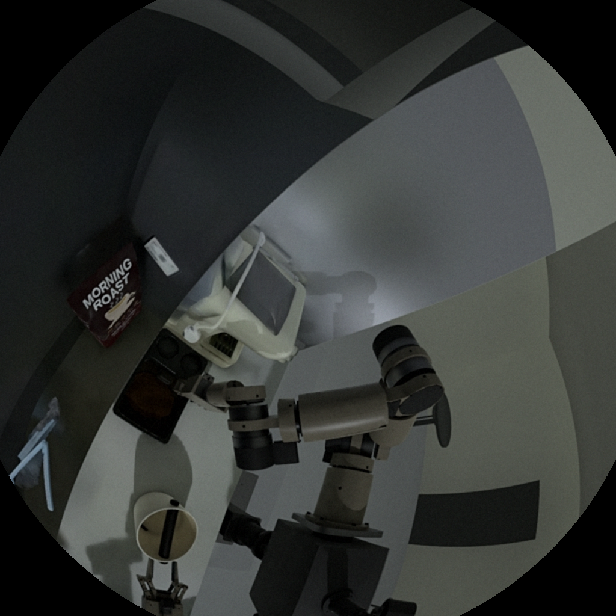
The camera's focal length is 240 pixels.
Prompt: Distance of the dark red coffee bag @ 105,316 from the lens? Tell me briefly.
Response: Maybe 0.274 m.

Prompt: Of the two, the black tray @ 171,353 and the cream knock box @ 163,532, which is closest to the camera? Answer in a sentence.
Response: That would be the cream knock box.

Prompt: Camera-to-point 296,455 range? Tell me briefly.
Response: Close to 0.282 m.

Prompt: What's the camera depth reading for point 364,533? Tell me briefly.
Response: Roughly 0.322 m.

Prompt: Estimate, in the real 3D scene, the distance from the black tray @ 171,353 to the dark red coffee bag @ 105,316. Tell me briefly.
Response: Just about 0.266 m.

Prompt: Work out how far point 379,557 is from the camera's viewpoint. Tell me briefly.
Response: Roughly 0.275 m from the viewpoint.

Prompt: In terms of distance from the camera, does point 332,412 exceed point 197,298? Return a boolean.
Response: false

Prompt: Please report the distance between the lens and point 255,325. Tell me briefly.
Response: 0.426 m.

